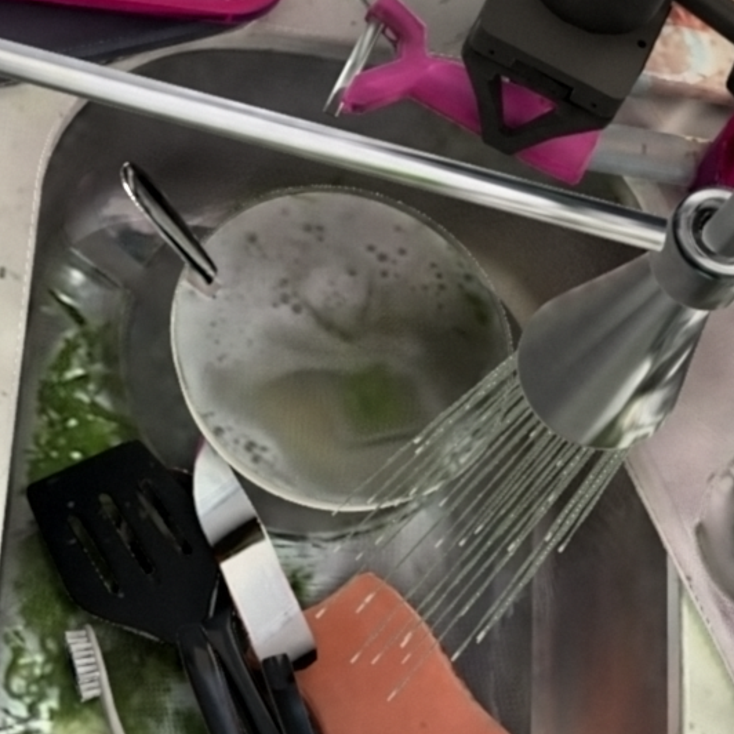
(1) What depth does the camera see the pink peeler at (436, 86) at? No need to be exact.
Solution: 38 inches
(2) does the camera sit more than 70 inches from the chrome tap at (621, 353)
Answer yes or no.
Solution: no
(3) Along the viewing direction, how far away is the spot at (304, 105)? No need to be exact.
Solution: 43 inches
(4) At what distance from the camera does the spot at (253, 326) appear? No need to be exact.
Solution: 43 inches
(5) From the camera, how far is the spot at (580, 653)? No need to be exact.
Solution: 42 inches
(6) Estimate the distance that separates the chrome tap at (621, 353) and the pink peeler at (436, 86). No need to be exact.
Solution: 12 inches
